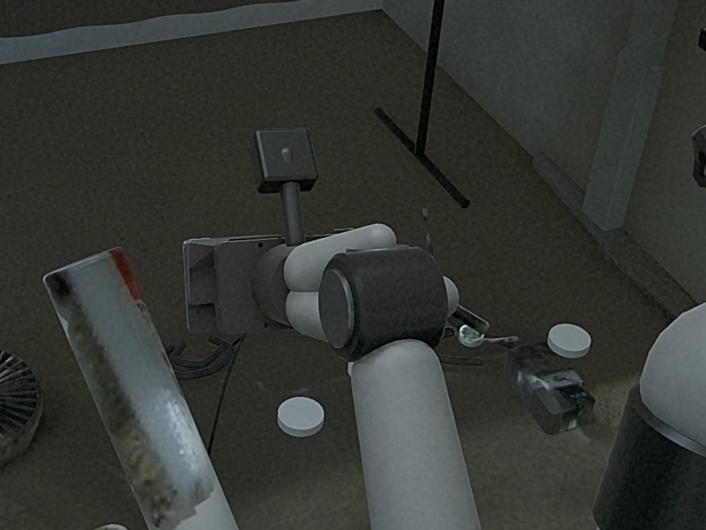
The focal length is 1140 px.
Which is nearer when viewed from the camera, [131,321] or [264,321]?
[264,321]

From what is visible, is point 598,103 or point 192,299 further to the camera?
point 598,103

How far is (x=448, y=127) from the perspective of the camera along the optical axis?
2605mm

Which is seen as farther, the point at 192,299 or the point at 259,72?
the point at 259,72

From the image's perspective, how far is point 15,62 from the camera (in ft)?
8.849

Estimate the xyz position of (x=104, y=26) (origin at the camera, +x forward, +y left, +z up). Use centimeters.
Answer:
(275.1, 59.8, 57.4)

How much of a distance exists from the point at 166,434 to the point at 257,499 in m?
0.291

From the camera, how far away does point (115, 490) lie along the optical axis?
1.679 m

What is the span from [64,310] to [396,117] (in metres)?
1.341

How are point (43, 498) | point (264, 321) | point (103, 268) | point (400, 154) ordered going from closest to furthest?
point (264, 321), point (103, 268), point (43, 498), point (400, 154)

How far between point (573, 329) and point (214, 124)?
123.2cm

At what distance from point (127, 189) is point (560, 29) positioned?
3.089ft

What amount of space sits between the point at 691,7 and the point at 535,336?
63.0 cm

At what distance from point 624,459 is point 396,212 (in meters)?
1.846

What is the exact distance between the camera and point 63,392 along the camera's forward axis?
6.018 ft

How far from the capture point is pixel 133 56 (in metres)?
2.765

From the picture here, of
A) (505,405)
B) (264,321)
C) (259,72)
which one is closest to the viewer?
(264,321)

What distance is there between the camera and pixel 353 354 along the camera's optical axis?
653 millimetres

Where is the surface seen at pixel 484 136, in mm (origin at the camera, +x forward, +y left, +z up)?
(2585, -297, 290)

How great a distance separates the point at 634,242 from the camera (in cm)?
223.9

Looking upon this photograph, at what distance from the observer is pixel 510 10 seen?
251.0 cm

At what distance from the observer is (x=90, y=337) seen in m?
1.422

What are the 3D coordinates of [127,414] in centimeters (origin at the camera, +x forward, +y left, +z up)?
(143.4, 28.4, -18.9)
